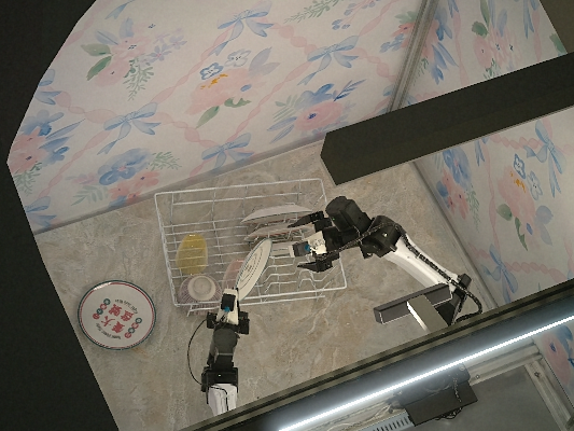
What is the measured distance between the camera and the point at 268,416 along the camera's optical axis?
3620 mm

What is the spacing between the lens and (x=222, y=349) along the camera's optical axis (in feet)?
14.134

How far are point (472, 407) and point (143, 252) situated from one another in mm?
929

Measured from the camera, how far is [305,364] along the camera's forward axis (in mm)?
4723

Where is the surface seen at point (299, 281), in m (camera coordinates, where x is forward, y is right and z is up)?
(4.842, 0.033, -0.172)

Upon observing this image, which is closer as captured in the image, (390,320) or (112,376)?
(390,320)

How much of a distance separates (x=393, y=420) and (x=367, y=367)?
1.053 meters

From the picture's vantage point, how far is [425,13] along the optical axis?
473.8 centimetres

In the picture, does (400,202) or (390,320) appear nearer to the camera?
(390,320)

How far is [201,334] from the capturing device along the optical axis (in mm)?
4727

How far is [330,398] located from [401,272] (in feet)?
4.189

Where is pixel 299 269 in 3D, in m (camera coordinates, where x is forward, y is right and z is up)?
(4.860, 0.034, -0.141)

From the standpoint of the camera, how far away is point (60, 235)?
4.816 m

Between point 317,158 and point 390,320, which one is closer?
point 390,320

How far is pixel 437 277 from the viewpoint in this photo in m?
4.323

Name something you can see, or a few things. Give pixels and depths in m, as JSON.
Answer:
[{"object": "large white plate", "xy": [102, 315], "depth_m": 4.709}, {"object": "yellow clear glass", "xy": [196, 256], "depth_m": 4.717}]

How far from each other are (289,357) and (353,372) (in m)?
1.083

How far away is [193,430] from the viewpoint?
3.544 metres
